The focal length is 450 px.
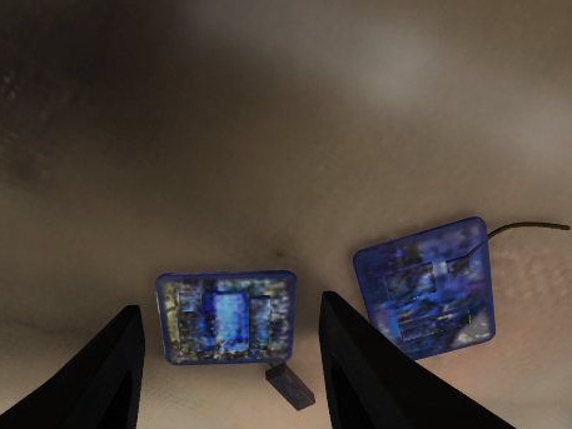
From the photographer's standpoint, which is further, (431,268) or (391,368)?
(431,268)

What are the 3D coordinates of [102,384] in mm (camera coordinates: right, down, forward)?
(-32, 30, 78)

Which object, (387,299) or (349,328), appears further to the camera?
(387,299)

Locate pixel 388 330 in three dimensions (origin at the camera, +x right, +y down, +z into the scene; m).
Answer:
(0.026, 0.030, 0.116)

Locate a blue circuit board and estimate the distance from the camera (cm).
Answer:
[188,314], 10.7 cm

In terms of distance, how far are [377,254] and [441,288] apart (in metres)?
0.020

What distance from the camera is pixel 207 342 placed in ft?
0.364

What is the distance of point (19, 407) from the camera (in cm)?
6.6

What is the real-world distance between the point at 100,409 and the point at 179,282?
31 mm

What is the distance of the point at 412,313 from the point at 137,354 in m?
0.067

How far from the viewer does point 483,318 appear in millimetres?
117

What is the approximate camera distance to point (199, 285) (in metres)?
0.103

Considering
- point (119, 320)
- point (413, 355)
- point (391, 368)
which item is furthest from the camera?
point (413, 355)

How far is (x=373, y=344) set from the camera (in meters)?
0.082

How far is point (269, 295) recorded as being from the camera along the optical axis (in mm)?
106

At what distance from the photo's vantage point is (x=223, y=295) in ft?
0.344

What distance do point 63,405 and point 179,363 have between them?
50 mm

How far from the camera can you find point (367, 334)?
86mm
